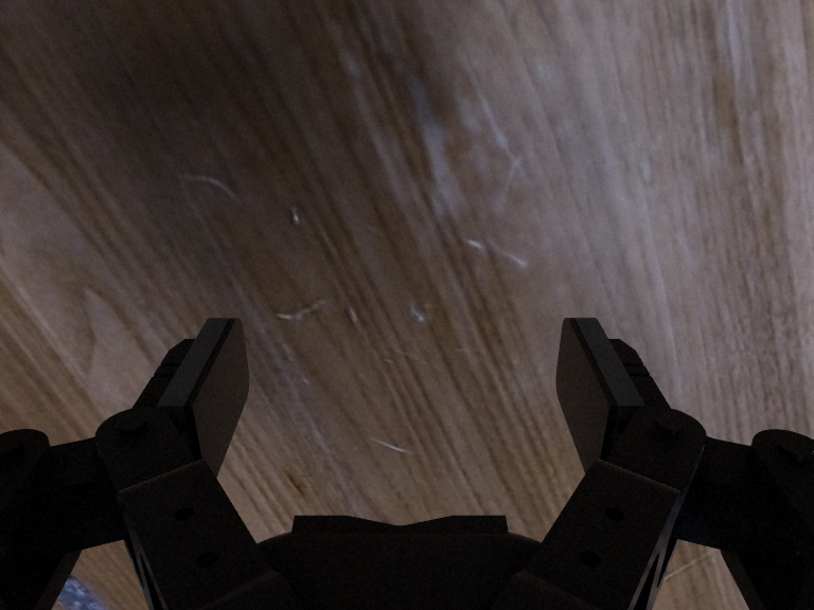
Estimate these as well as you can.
(1) I'm trying to aim at the spot at pixel 459,156 — tell me the sideways and up/down shift.
Solution: 0.019 m to the right and 0.026 m up to line up with the spot at pixel 459,156.
(2) how far in front of the tool tip is the spot at pixel 454,372, along the approach
Solution: 0.081 m along the approach axis.
(3) pointing at the spot at pixel 285,182: required horizontal and vertical move
Solution: Needs 0.041 m to the left and 0.016 m up to point at the spot at pixel 285,182.
(4) The spot at pixel 454,372 sideways from the fingers: how far?
Solution: About 0.020 m to the right.
(5) How far must the end effector move forward until its tips are level with the spot at pixel 285,182?
Solution: The spot at pixel 285,182 is 0.082 m ahead.
